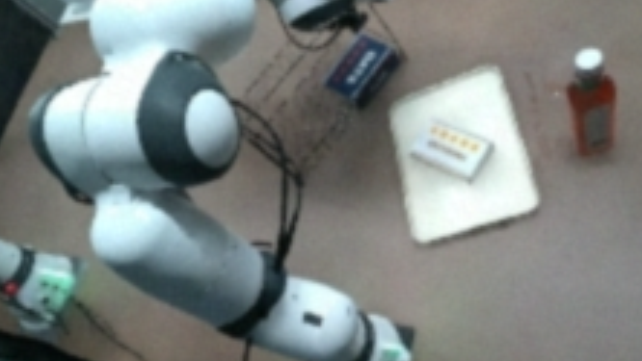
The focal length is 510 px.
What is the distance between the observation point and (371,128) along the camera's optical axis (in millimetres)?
1244

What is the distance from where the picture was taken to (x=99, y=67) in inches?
77.70

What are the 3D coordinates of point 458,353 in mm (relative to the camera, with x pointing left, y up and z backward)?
(-262, -326, -897)

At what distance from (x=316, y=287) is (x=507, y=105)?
2.127 ft

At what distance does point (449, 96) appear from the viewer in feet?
3.84

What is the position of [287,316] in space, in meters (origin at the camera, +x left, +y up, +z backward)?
(0.039, -0.180, -0.651)

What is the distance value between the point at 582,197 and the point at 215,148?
74.3cm

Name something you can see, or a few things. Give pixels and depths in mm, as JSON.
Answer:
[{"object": "beverage bottle", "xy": [588, 116], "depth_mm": 842}, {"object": "white tray", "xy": [426, 206], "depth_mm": 1070}, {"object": "white food box", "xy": [438, 140], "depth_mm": 1089}]

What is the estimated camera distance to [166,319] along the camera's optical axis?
128.3 centimetres

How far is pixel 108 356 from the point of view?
1320 millimetres

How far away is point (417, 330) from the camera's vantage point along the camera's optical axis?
0.95 meters

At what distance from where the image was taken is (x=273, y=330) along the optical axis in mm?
660

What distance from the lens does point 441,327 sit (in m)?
0.94
